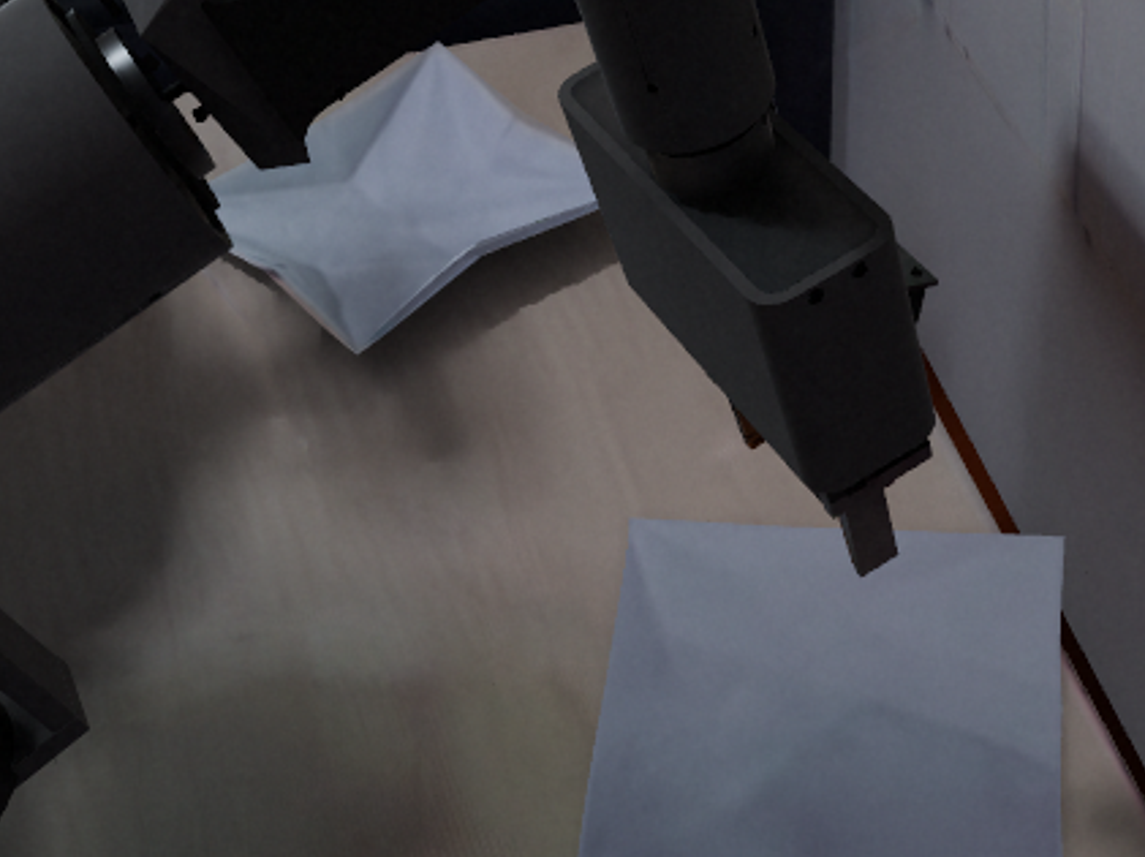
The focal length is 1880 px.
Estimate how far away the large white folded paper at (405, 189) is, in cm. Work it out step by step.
Actual span ≈ 18.3 cm
Opposite edges: (273, 271), (527, 114)
Apparent span = √((527 - 273)² + (271 - 114)²) = 299 px
Distance from the camera = focal length · actual span / apparent span = 1880 · 18.3 / 299 = 115.1 cm
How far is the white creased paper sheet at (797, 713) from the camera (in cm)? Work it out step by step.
Actual span ≈ 20.8 cm
Opposite edges: (601, 705), (1060, 725)
Apparent span = √((1060 - 601)² + (725 - 705)²) = 459 px
Distance from the camera = focal length · actual span / apparent span = 1880 · 20.8 / 459 = 85.2 cm
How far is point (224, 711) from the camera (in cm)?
88.4
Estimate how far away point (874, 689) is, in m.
0.865
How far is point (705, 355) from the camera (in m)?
0.602
